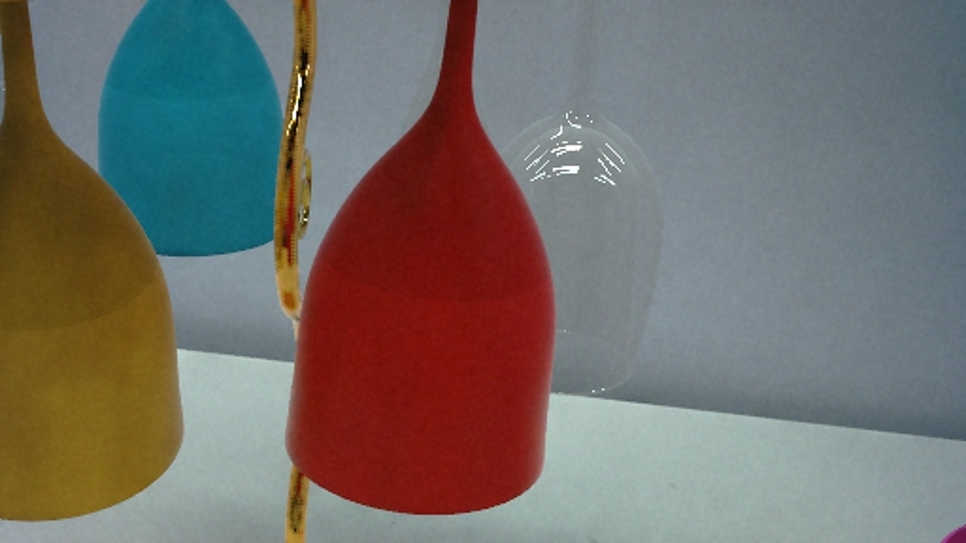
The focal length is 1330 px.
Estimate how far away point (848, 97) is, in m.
0.761
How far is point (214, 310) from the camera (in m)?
0.852
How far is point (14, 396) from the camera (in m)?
0.382
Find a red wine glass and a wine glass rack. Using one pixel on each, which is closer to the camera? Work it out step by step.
Red wine glass: pixel (453, 345), depth ≈ 37.4 cm
Wine glass rack: pixel (306, 49), depth ≈ 46.1 cm
Compare the depths: 37.4 < 46.1
Answer: red wine glass
